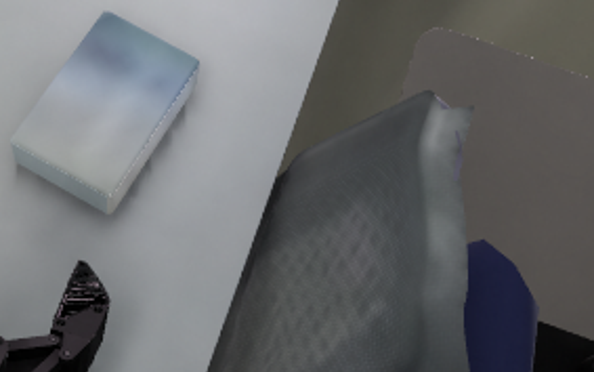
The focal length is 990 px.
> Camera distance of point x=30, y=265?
64.5 centimetres
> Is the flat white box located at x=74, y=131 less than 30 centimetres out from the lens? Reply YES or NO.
NO
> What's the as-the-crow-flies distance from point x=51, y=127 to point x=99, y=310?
16.3 centimetres
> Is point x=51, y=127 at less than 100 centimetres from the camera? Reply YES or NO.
YES
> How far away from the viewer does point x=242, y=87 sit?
72.6 centimetres
